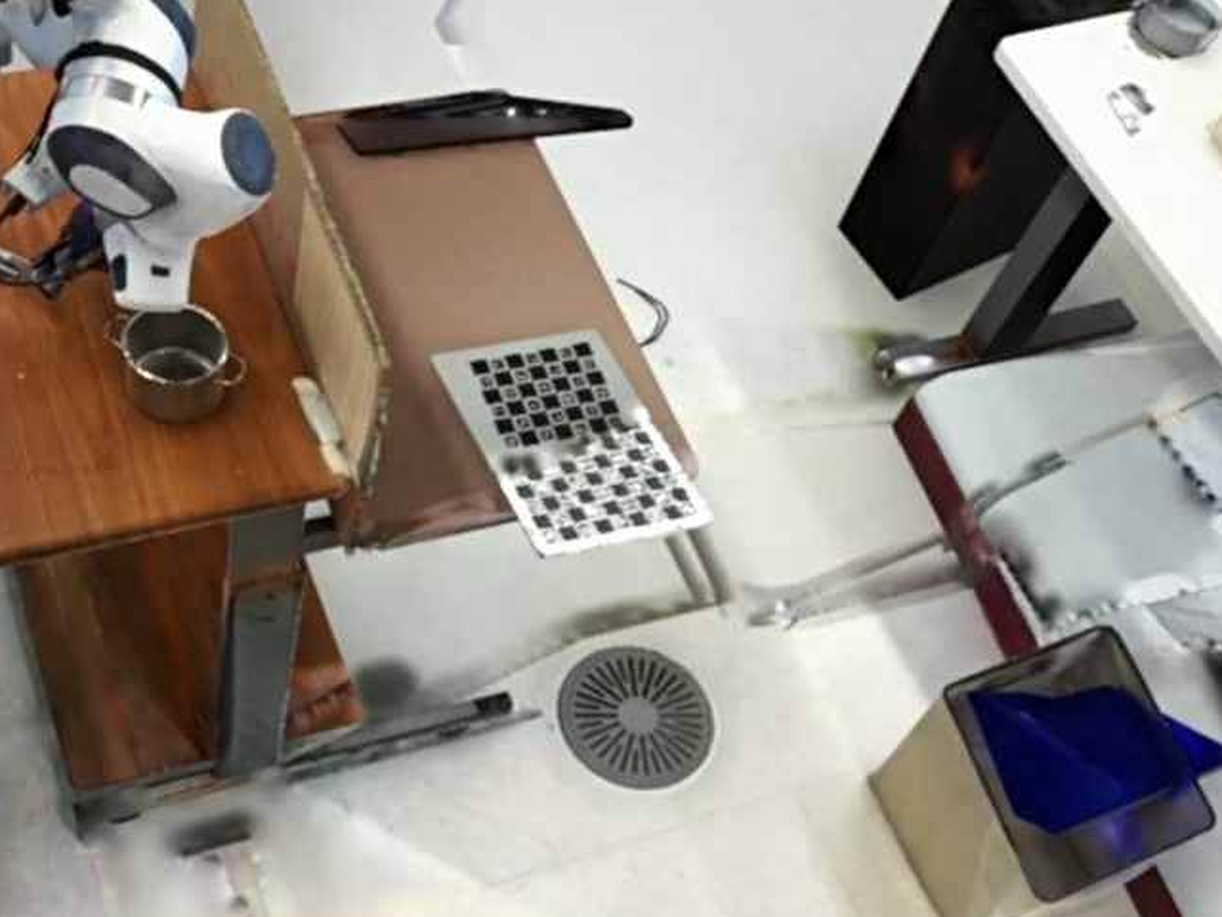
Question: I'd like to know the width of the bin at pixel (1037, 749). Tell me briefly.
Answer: I'd put it at 0.39 m.

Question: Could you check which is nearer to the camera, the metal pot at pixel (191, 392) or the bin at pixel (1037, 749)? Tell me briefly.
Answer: It looks like the metal pot is nearer.

